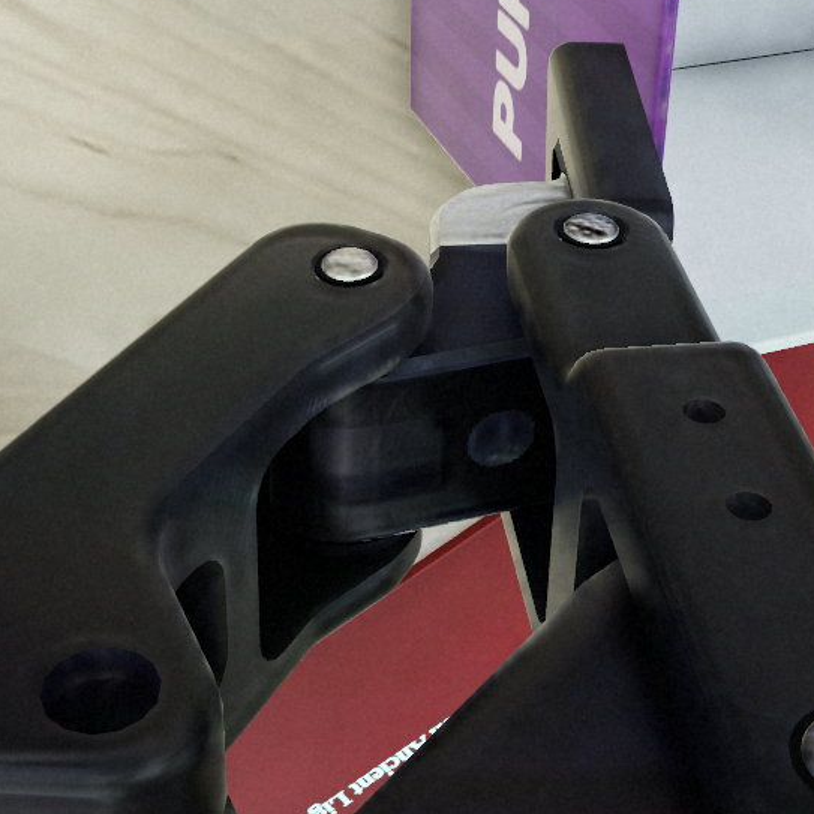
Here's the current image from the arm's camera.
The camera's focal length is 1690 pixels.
the surface at (466, 531) forward distance from tips along the approach axis = 56 millimeters
gap fingertips the surface at (0, 12) = 118 millimeters
